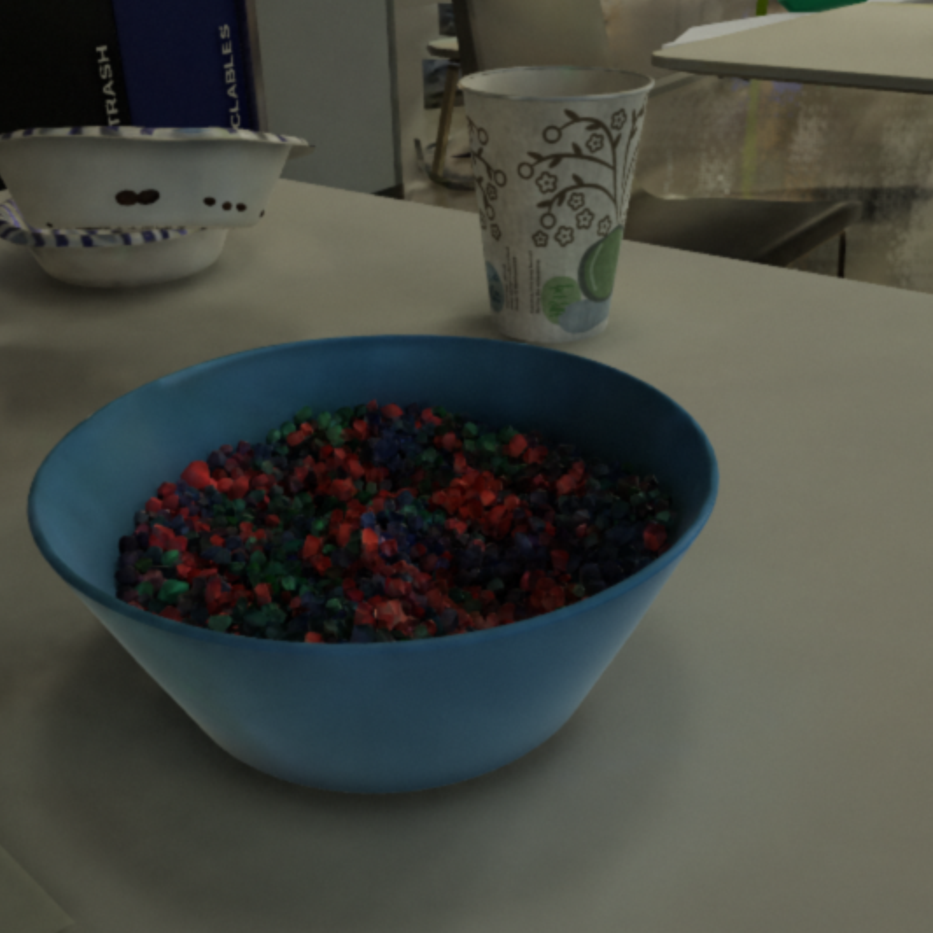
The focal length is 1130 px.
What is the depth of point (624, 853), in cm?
26.5
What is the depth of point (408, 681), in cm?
23.2
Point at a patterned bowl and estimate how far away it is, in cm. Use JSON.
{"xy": [42, 188], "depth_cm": 45.5}
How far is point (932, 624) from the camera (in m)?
0.34
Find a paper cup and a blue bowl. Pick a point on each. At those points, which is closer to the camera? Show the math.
Paper cup: pixel (587, 146), depth ≈ 49.2 cm
Blue bowl: pixel (471, 704), depth ≈ 24.7 cm
Compare the depths: 24.7 < 49.2
Closer: blue bowl
